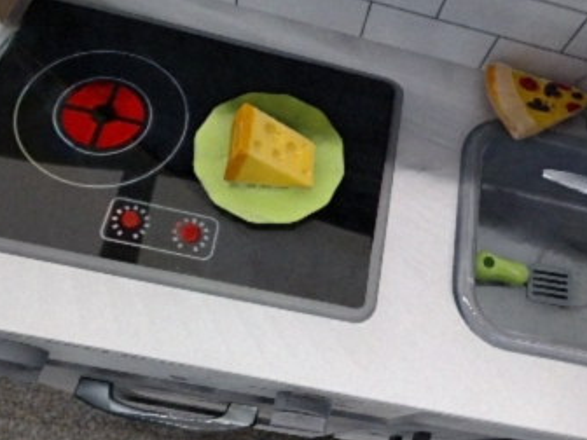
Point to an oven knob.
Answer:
(290, 405)

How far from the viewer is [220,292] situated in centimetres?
31.3

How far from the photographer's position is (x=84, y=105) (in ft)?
1.18

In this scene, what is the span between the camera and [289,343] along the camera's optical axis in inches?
12.09

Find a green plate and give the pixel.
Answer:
(208, 151)

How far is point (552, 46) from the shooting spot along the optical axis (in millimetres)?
378

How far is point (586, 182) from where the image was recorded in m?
0.34

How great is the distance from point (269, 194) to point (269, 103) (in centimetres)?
6.9

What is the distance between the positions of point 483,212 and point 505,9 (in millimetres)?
157

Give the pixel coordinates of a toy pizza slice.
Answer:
(526,96)

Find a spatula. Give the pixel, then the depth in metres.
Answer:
[490, 269], 0.383 metres

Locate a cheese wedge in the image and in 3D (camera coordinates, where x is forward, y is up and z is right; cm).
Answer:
(275,154), at (32.7, 4.0, -1.0)

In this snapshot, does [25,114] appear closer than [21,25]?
Yes

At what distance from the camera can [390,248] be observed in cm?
33.9

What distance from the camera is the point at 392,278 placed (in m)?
0.33

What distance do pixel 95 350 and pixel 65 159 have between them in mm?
121

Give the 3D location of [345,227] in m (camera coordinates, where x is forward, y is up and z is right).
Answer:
(0.338, -0.006, 0.035)

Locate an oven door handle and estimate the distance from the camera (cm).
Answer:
[91, 390], 40.5 cm

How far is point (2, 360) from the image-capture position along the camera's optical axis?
1.049 feet

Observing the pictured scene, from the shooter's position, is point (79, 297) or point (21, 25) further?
point (21, 25)

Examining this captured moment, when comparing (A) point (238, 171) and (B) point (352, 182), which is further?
(B) point (352, 182)

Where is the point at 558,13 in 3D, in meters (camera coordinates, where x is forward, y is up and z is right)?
(0.353, 0.145, 0.187)

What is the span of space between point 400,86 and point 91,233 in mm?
242
